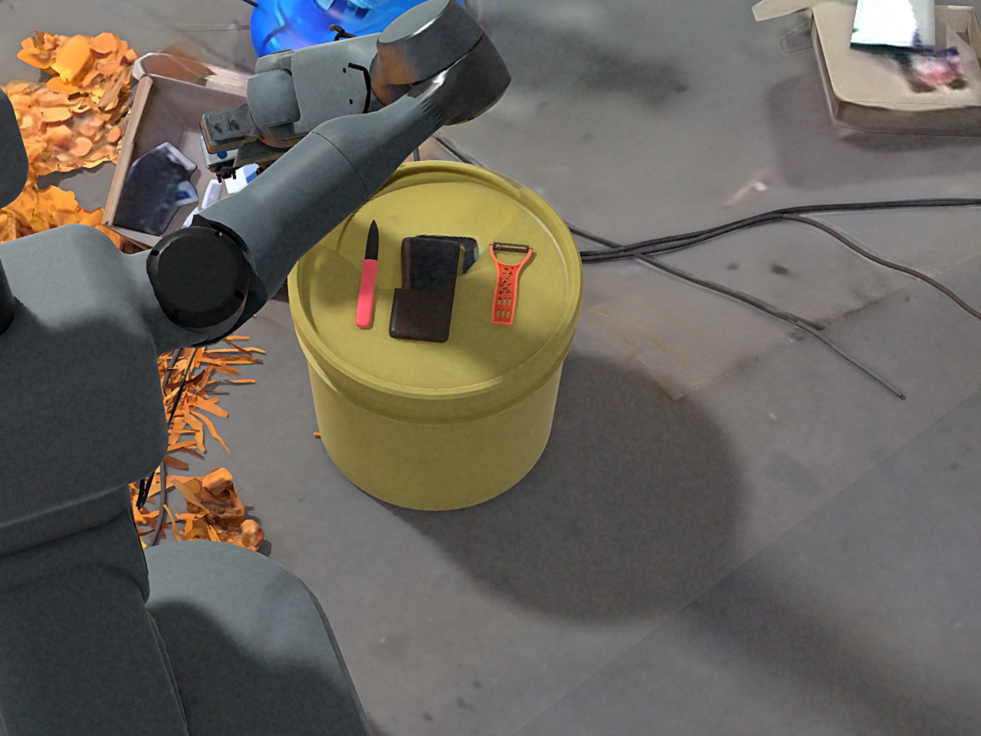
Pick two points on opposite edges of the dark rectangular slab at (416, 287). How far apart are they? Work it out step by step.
Real size ≈ 7.1 cm
Endpoints: (395, 285), (454, 293)
Size in pixels = sqrt((454 - 395)^2 + (293 - 285)^2) = 60 px
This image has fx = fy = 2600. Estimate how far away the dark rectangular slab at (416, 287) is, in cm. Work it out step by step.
Distance from the camera = focal length * real size / size in pixels = 2600 * 7.1 / 60 = 307.7 cm
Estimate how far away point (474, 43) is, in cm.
258.8
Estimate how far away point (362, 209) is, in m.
3.178
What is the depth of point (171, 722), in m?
2.580
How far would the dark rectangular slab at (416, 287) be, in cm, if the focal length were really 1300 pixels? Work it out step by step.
Distance from the camera = focal length * real size / size in pixels = 1300 * 7.1 / 60 = 153.8 cm
